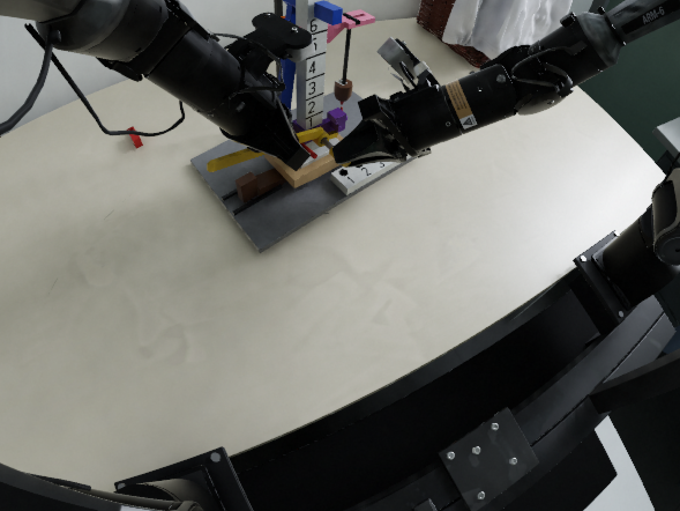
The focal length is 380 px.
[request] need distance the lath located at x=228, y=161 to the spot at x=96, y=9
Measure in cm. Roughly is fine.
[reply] 25
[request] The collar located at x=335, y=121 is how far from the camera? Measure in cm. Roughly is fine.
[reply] 44
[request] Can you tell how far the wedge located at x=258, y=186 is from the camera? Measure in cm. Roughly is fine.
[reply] 47
